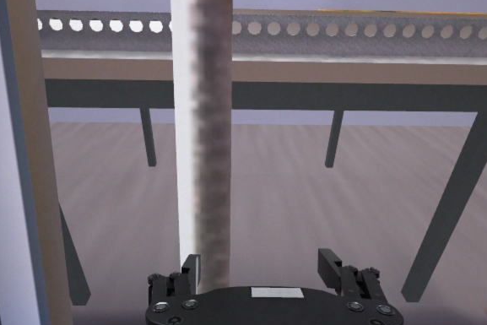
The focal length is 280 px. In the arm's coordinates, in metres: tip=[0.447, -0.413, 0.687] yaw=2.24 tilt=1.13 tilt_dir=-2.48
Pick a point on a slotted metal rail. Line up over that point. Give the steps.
Slotted metal rail: pixel (455, 44)
Going straight down, the gripper lands: below the image
Error right in the image ~ 0.205 m
Error up in the image ~ 0.186 m
Image right, in the arm's axes = (cos(yaw), sin(yaw)) = (cos(2.24), sin(2.24)) = (-0.620, 0.784)
Image up, in the arm's axes = (-sin(yaw), cos(yaw)) = (-0.784, -0.620)
Move = error right * image right + error up * image up = 0.205 * (-0.620, 0.784) + 0.186 * (-0.784, -0.620) = (-0.273, 0.045) m
New position = tip + move = (0.447, -0.413) + (-0.273, 0.045) = (0.174, -0.368) m
Length of the move = sqrt((-0.273)**2 + 0.045**2) = 0.277 m
Lined up already (within 0.02 m)? 0.277 >= 0.02, so no
